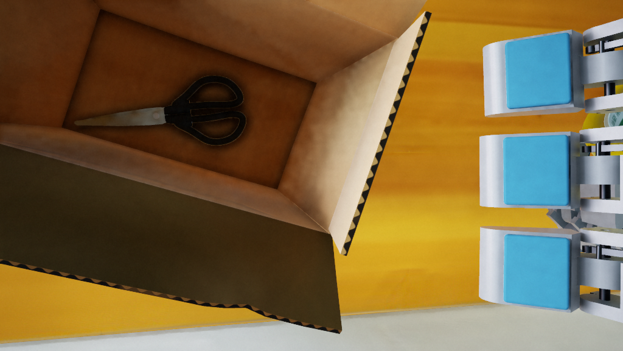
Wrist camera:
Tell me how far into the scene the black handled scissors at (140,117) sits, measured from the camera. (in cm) 40.9 centimetres.
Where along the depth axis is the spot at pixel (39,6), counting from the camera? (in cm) 29.1 centimetres.
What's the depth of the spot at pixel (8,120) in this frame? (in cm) 30.0 centimetres.
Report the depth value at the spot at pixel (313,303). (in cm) 20.1 centimetres.
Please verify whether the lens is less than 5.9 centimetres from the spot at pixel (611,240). No.
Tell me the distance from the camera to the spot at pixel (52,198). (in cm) 19.1 centimetres.
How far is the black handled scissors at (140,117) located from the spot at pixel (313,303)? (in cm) 29.2 centimetres.
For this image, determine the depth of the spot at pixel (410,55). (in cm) 18.7 centimetres.
